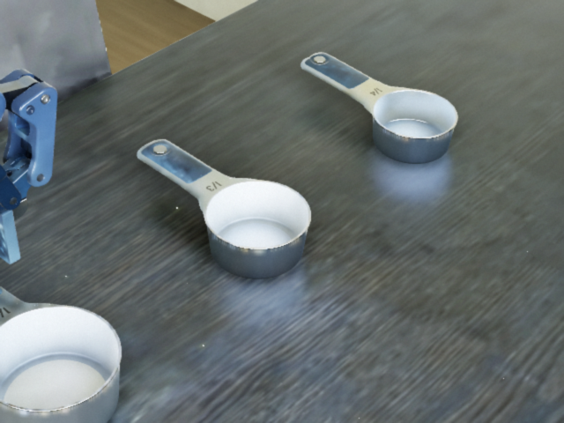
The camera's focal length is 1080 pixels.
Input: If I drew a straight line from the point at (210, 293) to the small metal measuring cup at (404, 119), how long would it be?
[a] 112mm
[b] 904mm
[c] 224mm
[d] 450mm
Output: c
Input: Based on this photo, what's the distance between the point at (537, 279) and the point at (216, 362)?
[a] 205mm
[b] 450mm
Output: a
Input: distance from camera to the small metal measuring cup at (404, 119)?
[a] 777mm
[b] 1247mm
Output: a
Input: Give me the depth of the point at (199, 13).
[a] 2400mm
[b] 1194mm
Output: a
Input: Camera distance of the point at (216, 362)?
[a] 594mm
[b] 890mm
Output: a
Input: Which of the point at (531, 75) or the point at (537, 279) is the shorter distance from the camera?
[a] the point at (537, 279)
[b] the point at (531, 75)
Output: a
